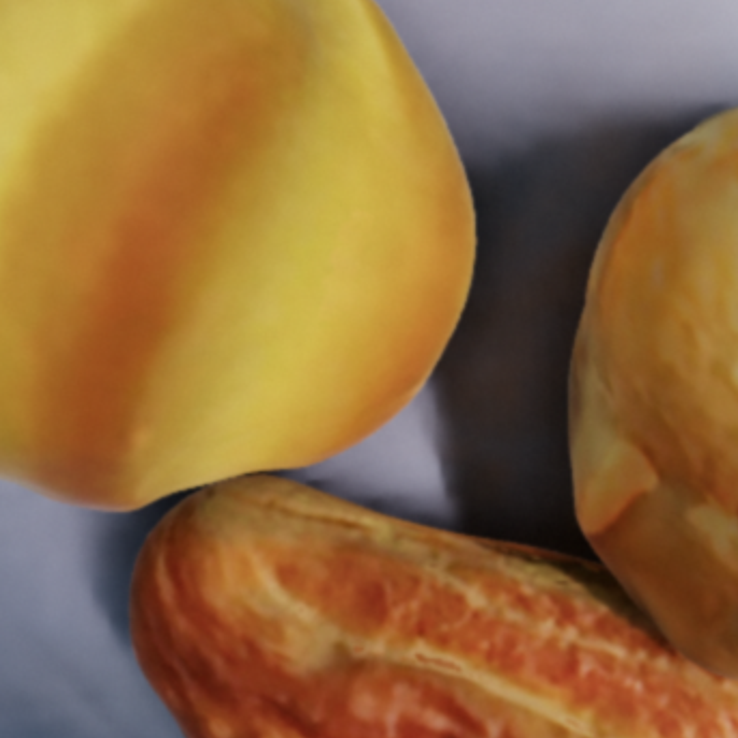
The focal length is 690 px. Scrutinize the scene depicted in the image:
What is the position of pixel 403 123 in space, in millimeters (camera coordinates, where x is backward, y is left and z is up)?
(-55, -2, 21)

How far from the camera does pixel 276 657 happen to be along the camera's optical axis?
0.245ft

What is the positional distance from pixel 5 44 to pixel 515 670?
0.081 meters

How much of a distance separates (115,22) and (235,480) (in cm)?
6.2

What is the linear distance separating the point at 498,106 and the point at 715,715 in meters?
0.082

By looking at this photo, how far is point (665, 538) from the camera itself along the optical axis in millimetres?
65

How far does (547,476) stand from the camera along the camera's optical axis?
9.7cm

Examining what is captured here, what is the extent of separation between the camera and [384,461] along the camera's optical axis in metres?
0.097

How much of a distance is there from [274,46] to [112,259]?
1.8 centimetres

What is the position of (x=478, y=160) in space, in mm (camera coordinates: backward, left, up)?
(-81, -13, 26)

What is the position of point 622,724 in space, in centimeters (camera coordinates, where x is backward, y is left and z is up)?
(-7.2, -3.1, -4.4)

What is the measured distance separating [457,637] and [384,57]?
6.5 cm

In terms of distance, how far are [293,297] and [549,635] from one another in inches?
2.12

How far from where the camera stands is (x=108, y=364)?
0.147 ft

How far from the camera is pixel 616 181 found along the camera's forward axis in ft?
0.266

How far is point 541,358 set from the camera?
0.297 feet

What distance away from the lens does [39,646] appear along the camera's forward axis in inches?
4.44

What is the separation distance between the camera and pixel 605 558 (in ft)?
0.248
